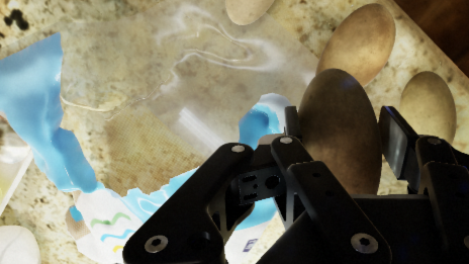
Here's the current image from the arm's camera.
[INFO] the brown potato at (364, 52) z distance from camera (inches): 10
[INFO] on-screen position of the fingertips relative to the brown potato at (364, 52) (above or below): below
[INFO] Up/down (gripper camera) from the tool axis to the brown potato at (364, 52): up
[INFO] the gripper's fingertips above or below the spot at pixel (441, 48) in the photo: below
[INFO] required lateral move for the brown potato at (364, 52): right
